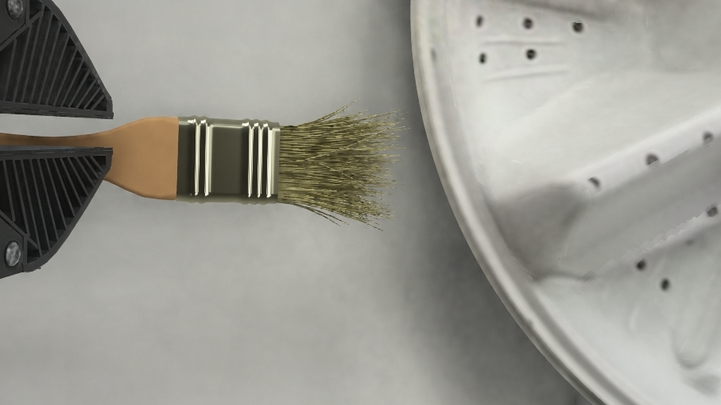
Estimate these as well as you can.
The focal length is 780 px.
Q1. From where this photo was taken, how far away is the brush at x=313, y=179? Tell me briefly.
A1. Roughly 219 millimetres from the viewpoint.

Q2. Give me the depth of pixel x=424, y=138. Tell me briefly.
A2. Around 280 millimetres.

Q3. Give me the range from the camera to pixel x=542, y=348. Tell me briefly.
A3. Around 248 millimetres.

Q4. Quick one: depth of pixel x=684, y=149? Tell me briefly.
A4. Roughly 235 millimetres from the viewpoint.

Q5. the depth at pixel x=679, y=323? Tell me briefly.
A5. Depth: 264 millimetres.

